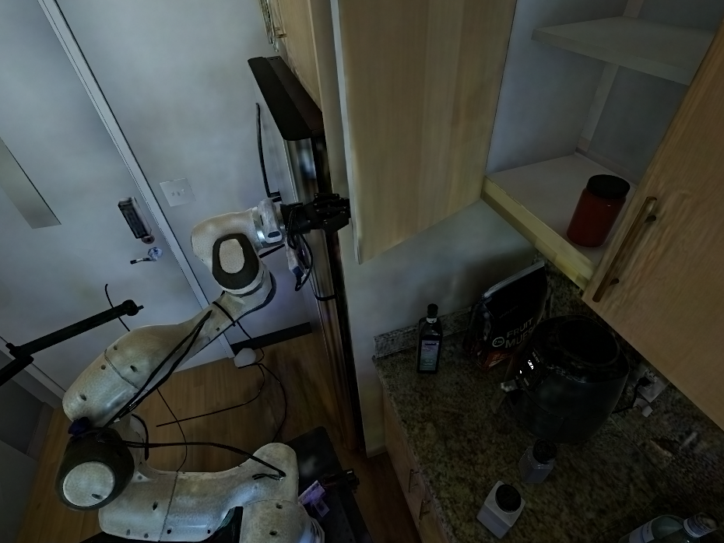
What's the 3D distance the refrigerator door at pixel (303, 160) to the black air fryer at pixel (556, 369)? 786 mm
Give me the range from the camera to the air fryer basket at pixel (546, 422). 1004 mm
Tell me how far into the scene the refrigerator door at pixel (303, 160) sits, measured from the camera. 816 mm
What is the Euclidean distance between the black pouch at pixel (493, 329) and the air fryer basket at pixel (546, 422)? 288 mm
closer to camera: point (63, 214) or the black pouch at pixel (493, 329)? The black pouch at pixel (493, 329)
